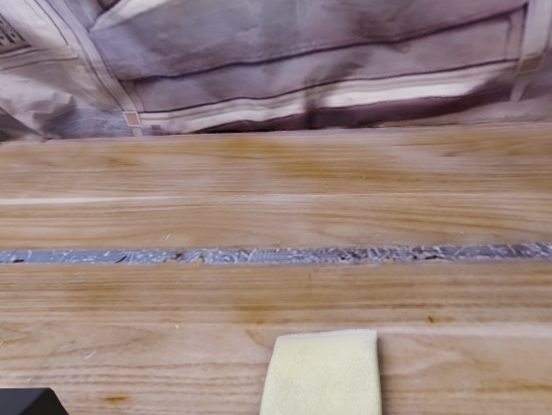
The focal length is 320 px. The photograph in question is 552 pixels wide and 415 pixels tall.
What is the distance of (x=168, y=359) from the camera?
0.790 feet

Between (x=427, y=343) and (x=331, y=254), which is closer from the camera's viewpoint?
(x=427, y=343)

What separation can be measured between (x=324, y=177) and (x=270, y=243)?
0.420ft

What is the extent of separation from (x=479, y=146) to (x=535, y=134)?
0.089 m

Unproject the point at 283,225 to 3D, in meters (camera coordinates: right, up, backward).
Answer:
(0.010, -0.021, -0.343)

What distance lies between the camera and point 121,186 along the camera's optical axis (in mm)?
447

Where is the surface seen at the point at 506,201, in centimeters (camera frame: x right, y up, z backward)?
(25.3, 0.6, -32.5)

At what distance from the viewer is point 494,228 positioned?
0.975 feet

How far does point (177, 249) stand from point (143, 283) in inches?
1.88

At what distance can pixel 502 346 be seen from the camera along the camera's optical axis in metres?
0.207

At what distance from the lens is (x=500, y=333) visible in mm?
215

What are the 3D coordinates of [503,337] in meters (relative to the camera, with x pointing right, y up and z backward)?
(0.169, -0.096, -0.212)

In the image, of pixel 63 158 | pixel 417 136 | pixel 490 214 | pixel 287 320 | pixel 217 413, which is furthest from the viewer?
pixel 63 158

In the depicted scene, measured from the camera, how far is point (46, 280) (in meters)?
0.326

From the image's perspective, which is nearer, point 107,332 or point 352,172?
point 107,332

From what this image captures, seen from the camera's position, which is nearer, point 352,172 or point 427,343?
point 427,343

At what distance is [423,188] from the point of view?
1.183 ft

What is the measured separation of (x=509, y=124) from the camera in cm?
45.1

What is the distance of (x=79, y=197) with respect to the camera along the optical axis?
0.438 m

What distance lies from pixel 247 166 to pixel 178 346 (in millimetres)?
260

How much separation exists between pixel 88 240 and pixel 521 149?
542 mm

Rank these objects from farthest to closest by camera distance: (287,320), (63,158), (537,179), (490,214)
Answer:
1. (63,158)
2. (537,179)
3. (490,214)
4. (287,320)

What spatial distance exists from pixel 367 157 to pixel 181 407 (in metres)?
0.352
